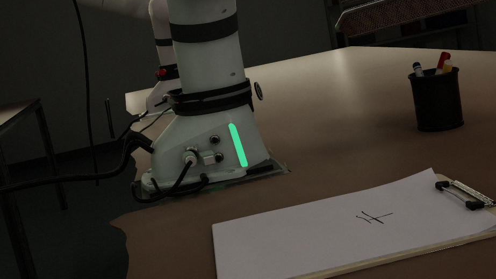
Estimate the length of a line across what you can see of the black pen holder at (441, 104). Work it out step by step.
Physical size ≈ 8.0 cm
Opposite edges: (413, 102), (460, 97)
Apparent size = √((460 − 413)² + (102 − 97)²) = 47 px
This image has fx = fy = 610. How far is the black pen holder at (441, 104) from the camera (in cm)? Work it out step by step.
Depth = focal length × physical size / apparent size = 610 × 8.0 / 47 = 103.8 cm
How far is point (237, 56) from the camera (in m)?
1.01
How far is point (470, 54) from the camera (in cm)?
201.2
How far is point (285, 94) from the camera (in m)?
1.89
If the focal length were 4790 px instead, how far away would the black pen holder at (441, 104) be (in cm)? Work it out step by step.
Depth = focal length × physical size / apparent size = 4790 × 8.0 / 47 = 815.3 cm
